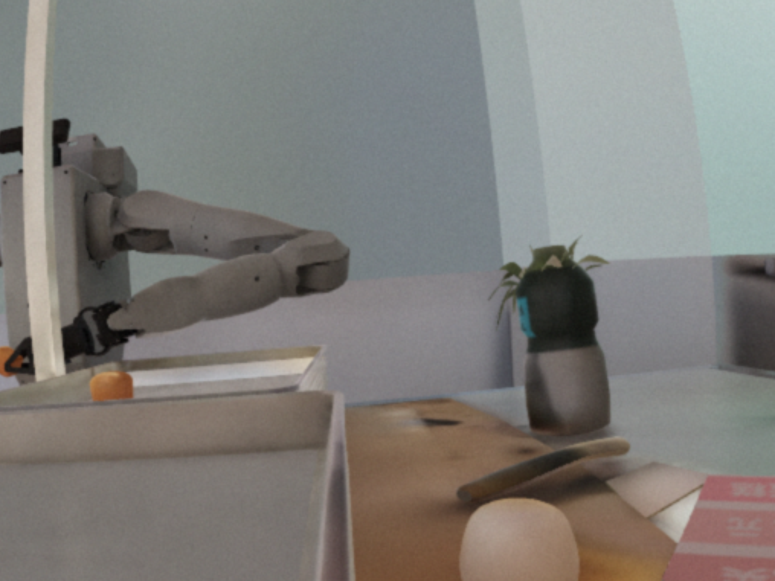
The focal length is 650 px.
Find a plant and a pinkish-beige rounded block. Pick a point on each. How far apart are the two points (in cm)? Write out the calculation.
Plant: pixel (549, 324), depth ≈ 77.9 cm
Pinkish-beige rounded block: pixel (522, 555), depth ≈ 33.2 cm
Gap in the image plane ≈ 19.6 cm
Depth gap = 77.9 - 33.2 = 44.7 cm
Total distance = √(gap in the image plane² + depth gap²) = √(19.6² + 44.7²) = 48.8 cm
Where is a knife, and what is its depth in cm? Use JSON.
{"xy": [510, 482], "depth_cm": 54.9}
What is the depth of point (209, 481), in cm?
43.8
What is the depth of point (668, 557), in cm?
37.7
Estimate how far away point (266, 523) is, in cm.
34.1
